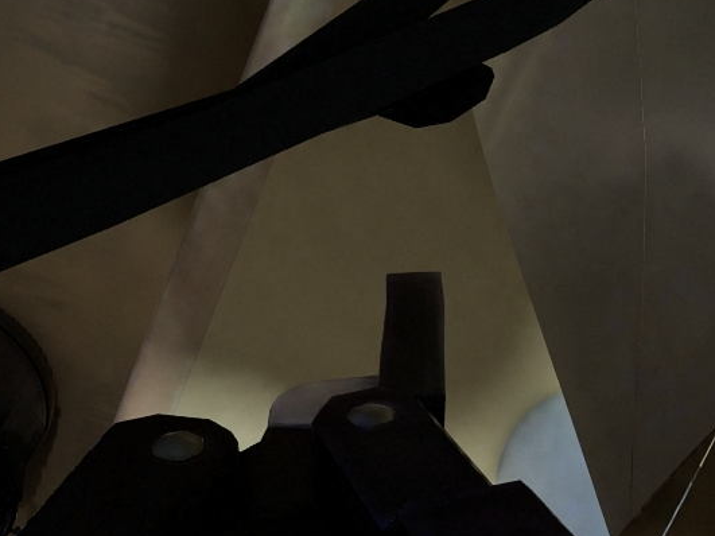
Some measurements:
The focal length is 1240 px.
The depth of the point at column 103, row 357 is 1.51m.
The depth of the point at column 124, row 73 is 1.36m.
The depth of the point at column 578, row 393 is 0.29m.
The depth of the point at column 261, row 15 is 1.34m.
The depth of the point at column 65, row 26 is 1.34m.
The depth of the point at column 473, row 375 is 0.66m.
